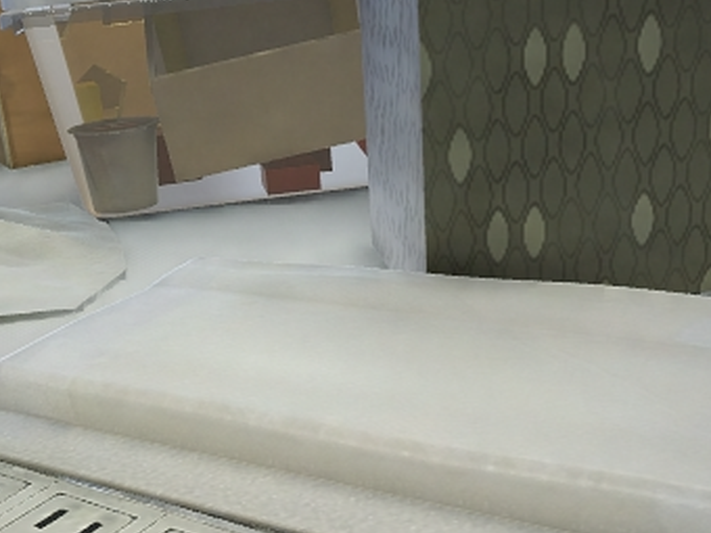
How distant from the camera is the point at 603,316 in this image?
1.035ft

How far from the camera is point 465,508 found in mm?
237

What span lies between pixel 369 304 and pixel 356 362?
4.8cm

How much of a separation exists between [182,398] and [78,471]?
0.113 feet

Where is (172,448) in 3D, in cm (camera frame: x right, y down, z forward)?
(-4.9, 4.9, 27.5)

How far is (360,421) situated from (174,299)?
0.12m

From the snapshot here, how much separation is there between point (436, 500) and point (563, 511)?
0.095 feet

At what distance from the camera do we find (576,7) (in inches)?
13.52

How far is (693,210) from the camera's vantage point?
36.9cm

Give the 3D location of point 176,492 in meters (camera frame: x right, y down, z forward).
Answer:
(-0.044, 0.056, 0.252)

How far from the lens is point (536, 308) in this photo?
326 millimetres

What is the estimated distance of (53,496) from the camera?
26.0 cm

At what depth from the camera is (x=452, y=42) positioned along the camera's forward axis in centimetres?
34.0

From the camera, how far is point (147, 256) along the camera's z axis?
47.8 cm
